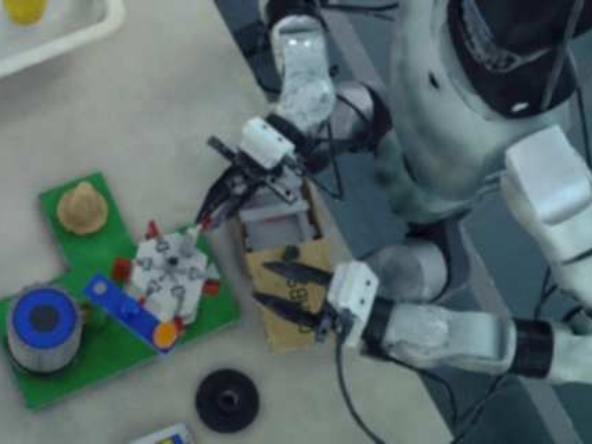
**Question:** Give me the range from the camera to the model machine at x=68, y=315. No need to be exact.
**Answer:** Approximately 1.1m

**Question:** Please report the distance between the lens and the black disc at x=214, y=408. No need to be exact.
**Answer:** Approximately 1.2m

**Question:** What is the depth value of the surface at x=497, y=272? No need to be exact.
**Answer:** Approximately 2.2m

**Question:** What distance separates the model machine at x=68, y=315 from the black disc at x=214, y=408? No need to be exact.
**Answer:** Approximately 0.2m

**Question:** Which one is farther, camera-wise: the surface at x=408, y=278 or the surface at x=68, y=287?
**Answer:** The surface at x=408, y=278

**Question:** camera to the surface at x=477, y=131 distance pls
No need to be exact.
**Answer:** Approximately 1.1m

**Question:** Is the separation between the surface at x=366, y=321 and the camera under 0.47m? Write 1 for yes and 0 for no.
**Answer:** 0

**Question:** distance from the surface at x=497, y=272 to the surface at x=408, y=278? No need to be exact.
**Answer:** Approximately 0.8m

